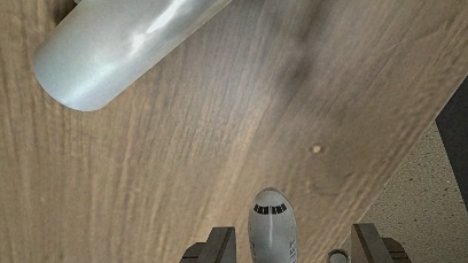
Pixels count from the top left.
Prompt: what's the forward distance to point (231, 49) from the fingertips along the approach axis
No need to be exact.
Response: Roughly 5 in

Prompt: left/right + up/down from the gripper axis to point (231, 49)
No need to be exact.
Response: 1 in left and 3 in up

